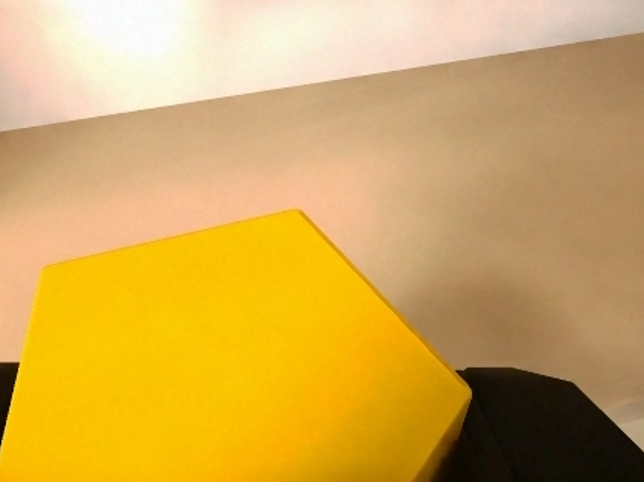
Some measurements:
Prompt: From this vantage point, how far off is the spot at pixel column 204, row 470?
Response: 6.6 cm

Prompt: Tell me how far into the scene the spot at pixel column 608, row 311 sits, measured from the camera.
Response: 17.6 cm

Prompt: What's the depth of the spot at pixel column 156, row 402 in this frame?
Response: 6.9 cm

Prompt: I'd like the distance from the camera to the spot at pixel column 216, row 38.
Response: 20.3 cm

Prompt: Tell me the distance from the viewpoint to the spot at pixel column 325, row 103.
Response: 21.6 cm

Prompt: How much distance separates the camera from the spot at pixel column 110, row 445?
Response: 6.7 cm

